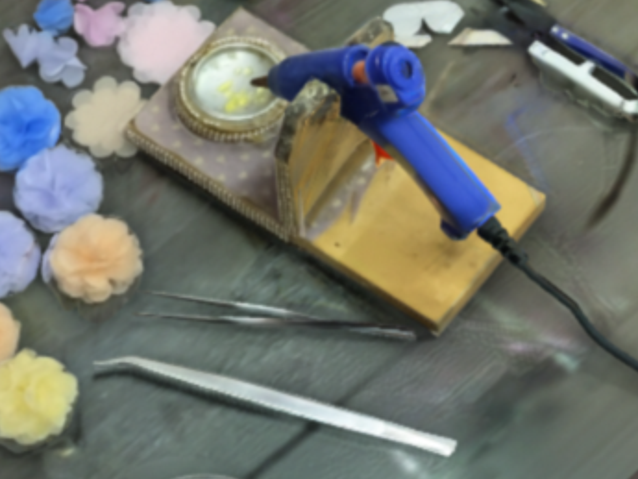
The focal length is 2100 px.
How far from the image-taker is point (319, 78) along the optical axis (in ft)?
3.55

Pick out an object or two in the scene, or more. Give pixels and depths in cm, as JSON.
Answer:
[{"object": "blue glue gun", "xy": [381, 87], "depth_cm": 104.1}]

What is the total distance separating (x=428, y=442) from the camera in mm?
1080

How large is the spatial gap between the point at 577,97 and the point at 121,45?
26.5 cm

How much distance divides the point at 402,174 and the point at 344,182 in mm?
32

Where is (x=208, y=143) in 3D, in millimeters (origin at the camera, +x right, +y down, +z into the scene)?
(-61, -53, 1162)

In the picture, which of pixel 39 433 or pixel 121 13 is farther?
pixel 121 13

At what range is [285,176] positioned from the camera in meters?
1.08

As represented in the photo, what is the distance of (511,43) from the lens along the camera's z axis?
120.5 centimetres

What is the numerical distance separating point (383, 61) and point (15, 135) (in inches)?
9.58

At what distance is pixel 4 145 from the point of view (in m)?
1.17

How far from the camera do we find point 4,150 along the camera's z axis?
1166 mm

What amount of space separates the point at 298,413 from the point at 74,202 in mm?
176

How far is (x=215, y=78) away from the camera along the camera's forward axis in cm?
117.9

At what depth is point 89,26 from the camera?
1.21 m

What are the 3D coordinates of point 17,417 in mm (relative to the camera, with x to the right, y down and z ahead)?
(-154, 91, 1084)

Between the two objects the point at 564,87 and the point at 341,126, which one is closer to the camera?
the point at 341,126

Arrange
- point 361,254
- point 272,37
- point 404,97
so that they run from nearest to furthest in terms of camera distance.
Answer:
point 404,97 → point 361,254 → point 272,37
